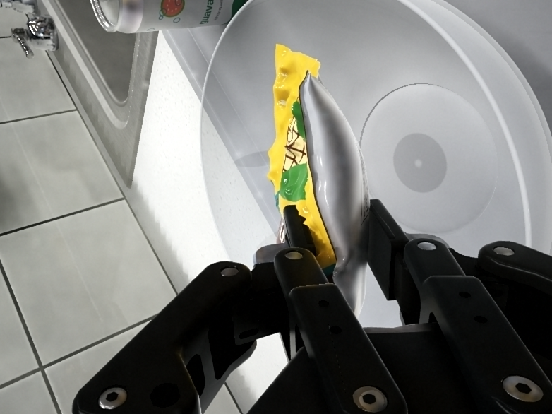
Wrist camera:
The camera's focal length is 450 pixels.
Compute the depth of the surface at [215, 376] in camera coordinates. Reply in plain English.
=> Estimated at 11.5 cm.
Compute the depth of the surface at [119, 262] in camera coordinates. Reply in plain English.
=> Estimated at 65.1 cm.
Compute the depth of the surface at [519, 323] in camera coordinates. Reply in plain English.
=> Estimated at 13.1 cm.
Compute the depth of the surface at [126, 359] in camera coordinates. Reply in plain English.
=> Estimated at 9.0 cm.
